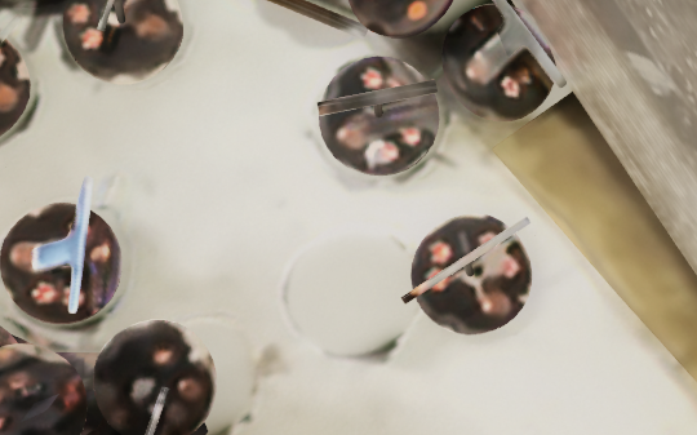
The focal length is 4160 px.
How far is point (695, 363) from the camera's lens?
87.7 centimetres

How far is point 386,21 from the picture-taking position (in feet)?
2.881

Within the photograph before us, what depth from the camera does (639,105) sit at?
2.768ft

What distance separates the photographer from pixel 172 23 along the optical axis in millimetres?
881

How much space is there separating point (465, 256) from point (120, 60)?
0.277 feet

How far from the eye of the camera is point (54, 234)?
866mm

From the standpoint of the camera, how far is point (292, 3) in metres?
0.881

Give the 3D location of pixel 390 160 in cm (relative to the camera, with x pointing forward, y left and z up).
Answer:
(87.8, -0.9, 1.2)

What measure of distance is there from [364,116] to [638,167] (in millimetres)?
60

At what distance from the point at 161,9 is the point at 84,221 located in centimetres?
5.4

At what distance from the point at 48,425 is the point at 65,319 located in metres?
0.030

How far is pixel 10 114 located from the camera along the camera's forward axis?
34.34 inches

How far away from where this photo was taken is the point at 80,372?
85.2 cm

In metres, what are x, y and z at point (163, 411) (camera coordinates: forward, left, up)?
(0.847, 0.038, -0.039)

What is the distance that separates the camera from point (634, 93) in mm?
843

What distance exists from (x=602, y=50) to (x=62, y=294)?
0.123 meters

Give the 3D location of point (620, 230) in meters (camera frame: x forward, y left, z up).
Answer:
(0.883, -0.058, -0.003)
